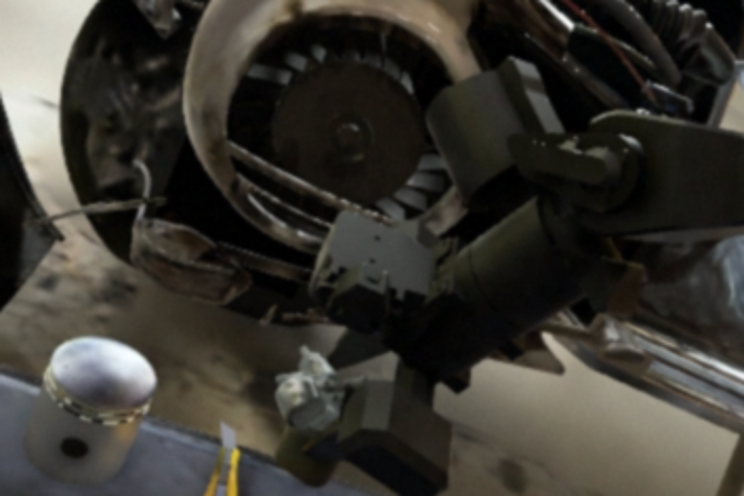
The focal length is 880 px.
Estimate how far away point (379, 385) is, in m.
0.450
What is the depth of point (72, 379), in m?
0.468
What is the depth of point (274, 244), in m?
0.781
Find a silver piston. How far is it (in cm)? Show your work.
Location: (95, 391)
Edges: (60, 481), (116, 340)
Size in pixels = sqrt((116 - 60)^2 + (481 - 340)^2) = 152 px
True size: about 8.4 cm
Depth = focal length * true size / size in pixels = 880 * 8.4 / 152 = 48.6 cm
